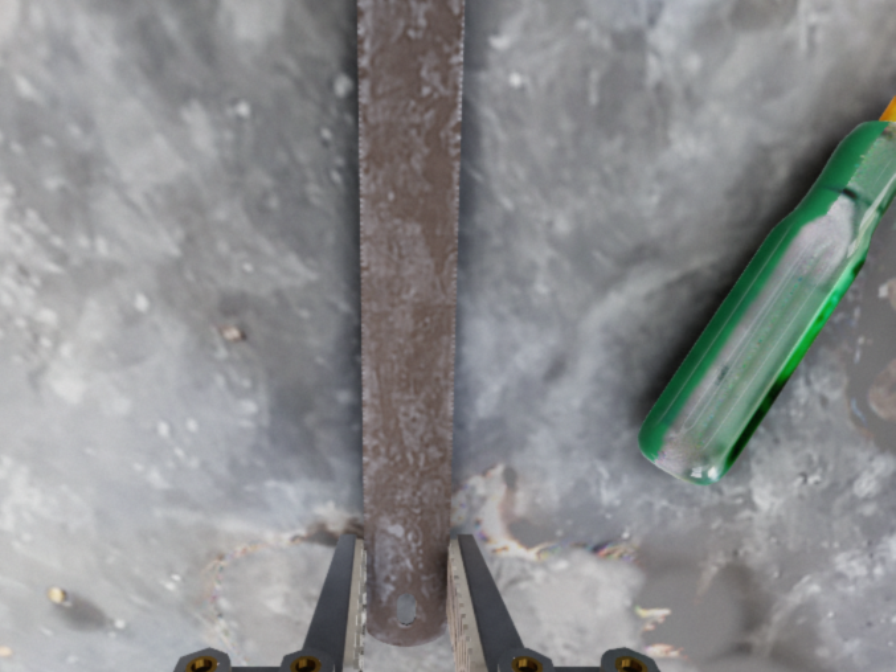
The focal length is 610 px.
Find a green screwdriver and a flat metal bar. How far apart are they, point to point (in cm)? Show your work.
Green screwdriver: pixel (696, 429), depth ≈ 15.6 cm
Flat metal bar: pixel (406, 291), depth ≈ 15.7 cm
Difference across the image ≈ 8.2 cm
Depth difference = 15.7 − 15.6 = 0.1 cm
Straight-line distance = √(difference across the image² + depth difference²) = √(8.2² + 0.1²) = 8.2 cm
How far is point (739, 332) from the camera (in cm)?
15.2
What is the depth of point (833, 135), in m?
0.157
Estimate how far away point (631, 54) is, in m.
0.152
